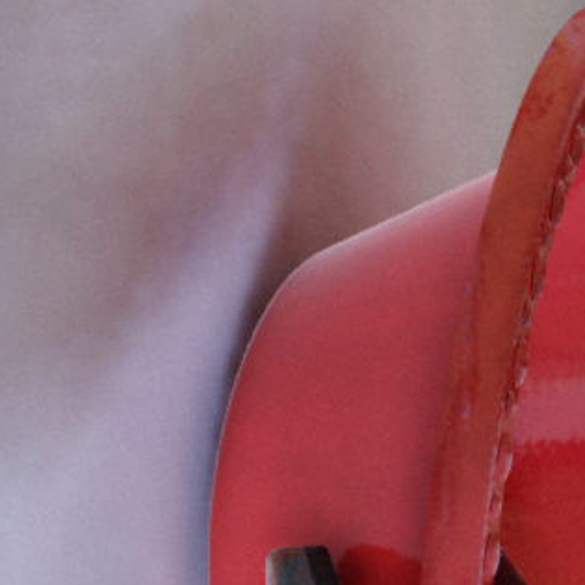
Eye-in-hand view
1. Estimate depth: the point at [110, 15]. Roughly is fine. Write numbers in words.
Sixteen centimetres
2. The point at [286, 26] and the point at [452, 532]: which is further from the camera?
The point at [286, 26]
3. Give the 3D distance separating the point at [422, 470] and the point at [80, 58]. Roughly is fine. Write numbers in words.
Six centimetres
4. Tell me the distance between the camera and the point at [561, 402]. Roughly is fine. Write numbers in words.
Twenty-six centimetres
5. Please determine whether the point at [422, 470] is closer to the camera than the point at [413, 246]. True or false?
True
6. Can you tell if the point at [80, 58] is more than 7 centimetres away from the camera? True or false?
True
